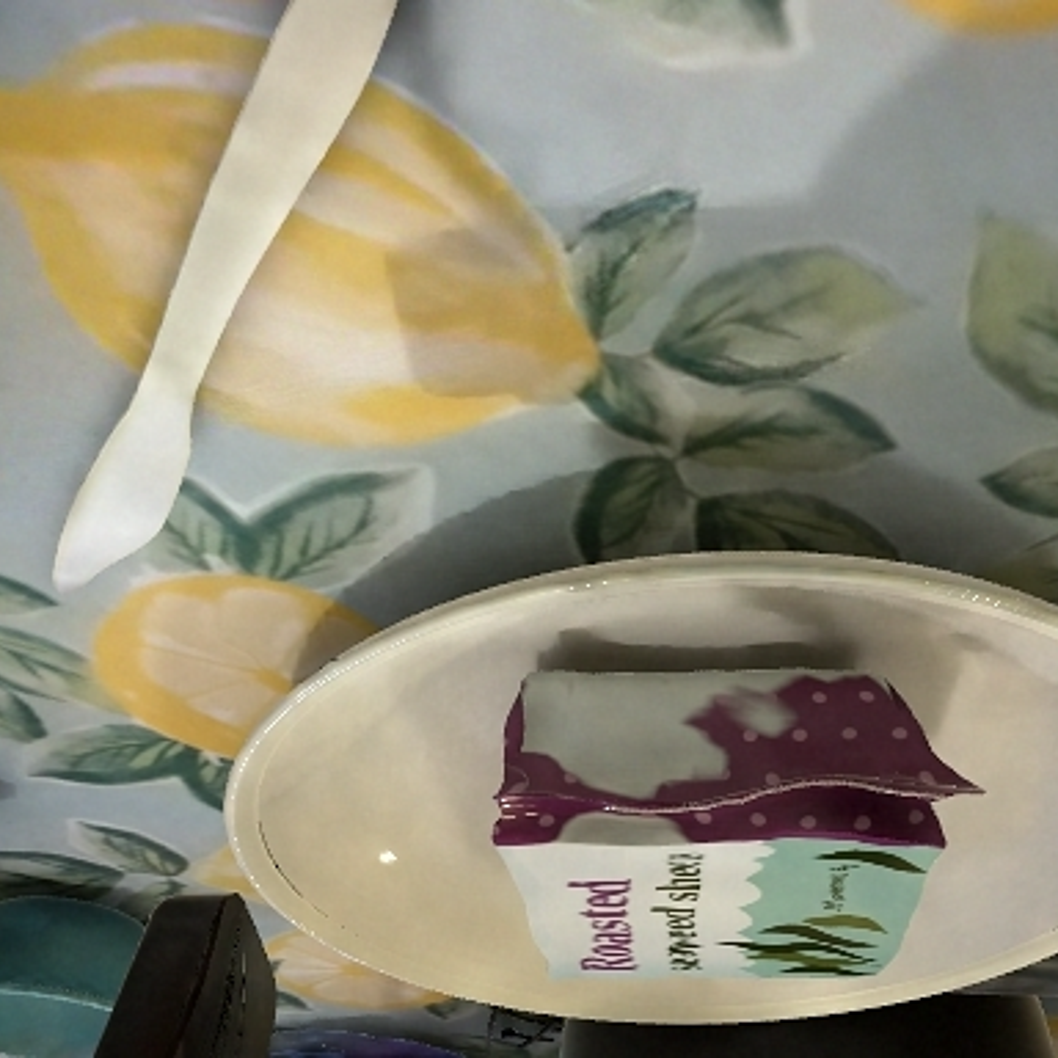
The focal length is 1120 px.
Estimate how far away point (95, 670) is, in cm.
24.9
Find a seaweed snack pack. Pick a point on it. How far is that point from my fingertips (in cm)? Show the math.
Where the fingertips would meet: pixel (678, 831), depth ≈ 12.2 cm
Seaweed snack pack: pixel (737, 792), depth ≈ 20.7 cm
Ahead = object depth − fingertip depth = 20.7 − 12.2 = 8.5 cm
Right of the fingertips ≈ 1.3 cm
Down from the fingertips ≈ 1.6 cm
Straight-line distance = √(ahead² + right² + down²) = √(8.5² + 1.3² + 1.6²) = 8.7 cm
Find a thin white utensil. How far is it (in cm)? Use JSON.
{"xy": [152, 425], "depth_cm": 18.8}
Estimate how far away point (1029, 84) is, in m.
0.147
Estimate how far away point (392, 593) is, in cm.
22.9
